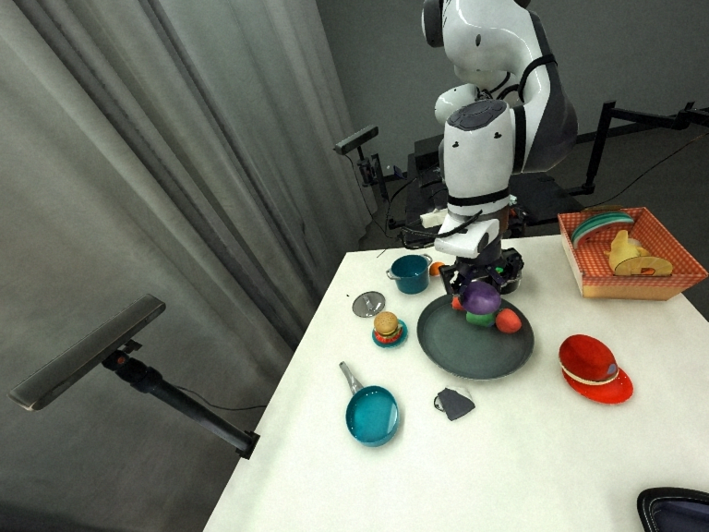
Query: Find the distance between the purple eggplant plushie @ (483, 296) and the red checkered basket @ (667, 269).
A. 33.5 inches
B. 13.9 inches
C. 21.6 inches
Result: B. 13.9 inches
Query: Find the distance between the blue frying pan @ (364, 416) and pixel (599, 216).
A. 15.9 inches
B. 30.9 inches
Result: B. 30.9 inches
Query: Find the distance between pixel (174, 201) and pixel (682, 248).
A. 39.4 inches
B. 58.3 inches
Result: B. 58.3 inches
Query: Find the distance between pixel (66, 267) and pixel (451, 397).
A. 42.1 inches
B. 20.6 inches
Result: A. 42.1 inches
Query: Find the distance between pixel (675, 477) and pixel (539, 270).
A. 28.2 inches
B. 11.6 inches
C. 18.1 inches
Result: C. 18.1 inches
Query: Range to the purple eggplant plushie @ (483, 296)?
A. 33.5 inches
B. 18.9 inches
Result: B. 18.9 inches
Query: What's the z-distance of the red checkered basket @ (667, 269) from the camera?
A. 18.6 inches
B. 9.6 inches
Result: A. 18.6 inches
Query: Range to the blue frying pan @ (364, 416)?
A. 21.2 inches
B. 31.9 inches
C. 14.1 inches
D. 9.3 inches
Result: A. 21.2 inches
